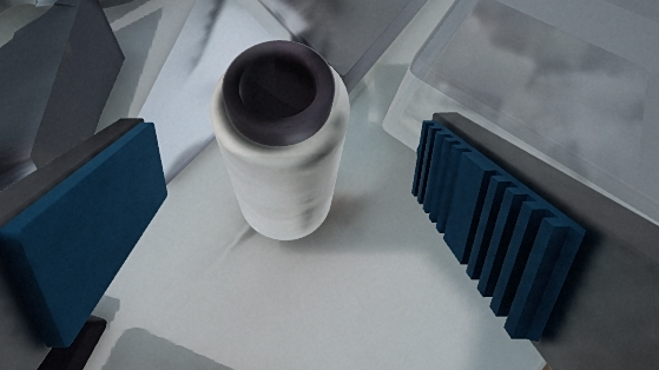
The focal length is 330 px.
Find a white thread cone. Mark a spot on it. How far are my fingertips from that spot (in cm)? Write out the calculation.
Where the fingertips would meet: at (287, 158), depth: about 8.7 cm
White thread cone: at (277, 121), depth: about 8.8 cm
Ahead = object depth - fingertip depth = 8.8 - 8.7 = 0.1 cm
Right of the fingertips: about -0.3 cm
Down from the fingertips: about -1.0 cm
Straight-line distance = sqrt(ahead^2 + right^2 + down^2) = sqrt(0.1^2 + (-0.3)^2 + (-1.0)^2) = 1.0 cm
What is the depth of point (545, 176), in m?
0.050
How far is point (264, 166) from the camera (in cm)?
9.6
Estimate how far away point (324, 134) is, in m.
0.096
